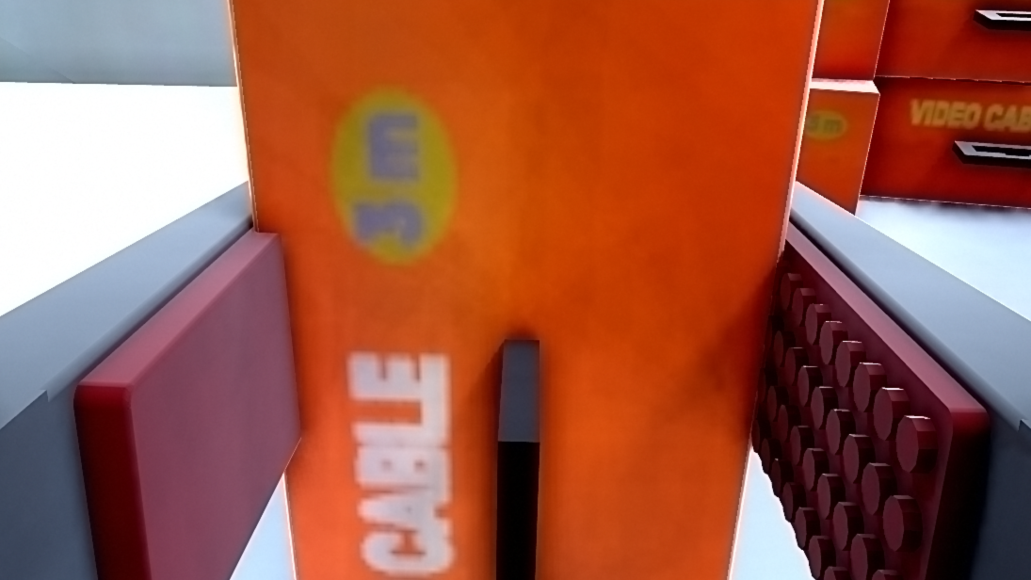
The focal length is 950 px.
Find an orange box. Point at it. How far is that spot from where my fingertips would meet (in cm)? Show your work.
Where the fingertips would meet: at (526, 279), depth ~ 10.6 cm
Orange box: at (475, 56), depth ~ 7.5 cm
Forward = object depth - fingertip depth = 7.5 - 10.6 = -3.1 cm
Right of the fingertips ~ -0.5 cm
Down from the fingertips ~ -1.7 cm
Straight-line distance = sqrt(forward**2 + right**2 + down**2) = sqrt((-3.1)**2 + (-0.5)**2 + (-1.7)**2) = 3.6 cm
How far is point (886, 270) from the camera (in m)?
0.071
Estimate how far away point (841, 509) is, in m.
0.064
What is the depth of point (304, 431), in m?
0.092
